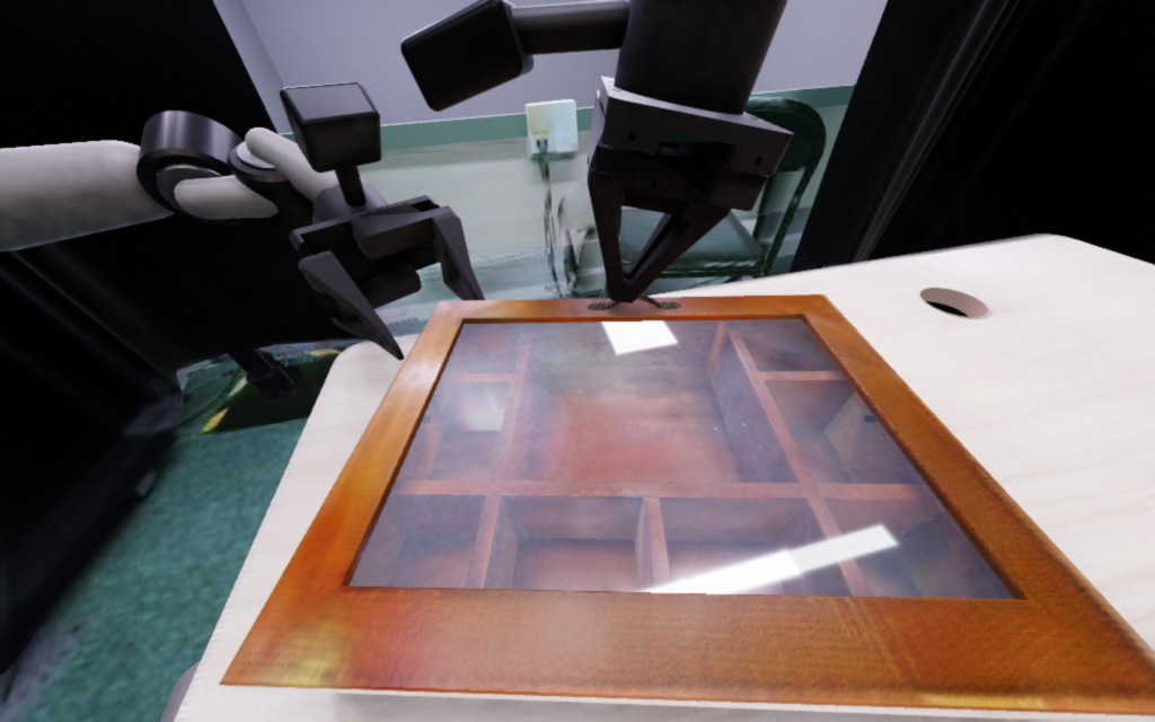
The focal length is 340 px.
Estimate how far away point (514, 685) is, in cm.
9.3
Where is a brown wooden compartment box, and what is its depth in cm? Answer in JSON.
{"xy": [861, 554], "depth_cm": 11.6}
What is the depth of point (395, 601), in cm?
10.8
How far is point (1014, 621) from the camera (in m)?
0.099
